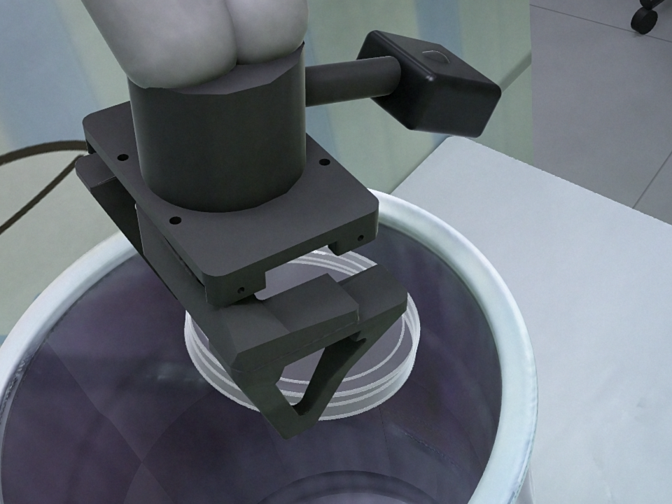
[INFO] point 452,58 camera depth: 0.384 metres.
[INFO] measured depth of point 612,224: 0.878 metres.
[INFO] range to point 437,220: 0.502 metres.
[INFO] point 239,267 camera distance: 0.303 metres.
